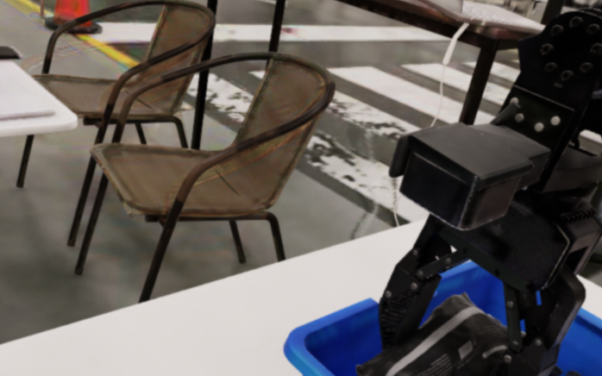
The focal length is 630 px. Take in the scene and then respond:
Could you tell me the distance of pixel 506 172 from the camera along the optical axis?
0.293 meters

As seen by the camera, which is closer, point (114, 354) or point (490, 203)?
point (490, 203)

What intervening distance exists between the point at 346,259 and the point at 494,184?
0.490 metres

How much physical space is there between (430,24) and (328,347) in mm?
1205

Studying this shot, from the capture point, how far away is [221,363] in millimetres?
553

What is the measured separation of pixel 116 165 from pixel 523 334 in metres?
1.354

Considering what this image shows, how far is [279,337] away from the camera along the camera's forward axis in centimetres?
60.3

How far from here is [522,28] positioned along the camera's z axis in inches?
56.90

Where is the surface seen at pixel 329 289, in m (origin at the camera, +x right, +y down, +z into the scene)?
(0.032, 0.112, 0.701)

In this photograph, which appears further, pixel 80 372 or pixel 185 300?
pixel 185 300

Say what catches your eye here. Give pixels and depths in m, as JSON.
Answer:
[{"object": "chair", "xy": [215, 182], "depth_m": 1.754}]

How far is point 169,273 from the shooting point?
6.647ft

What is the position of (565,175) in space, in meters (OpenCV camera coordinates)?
(0.142, -0.006, 0.350)

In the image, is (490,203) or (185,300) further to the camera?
(185,300)

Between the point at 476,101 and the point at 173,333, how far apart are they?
1106 millimetres

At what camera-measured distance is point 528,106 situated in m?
0.336

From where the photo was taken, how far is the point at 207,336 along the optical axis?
0.583 meters

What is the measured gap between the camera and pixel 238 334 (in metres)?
0.596
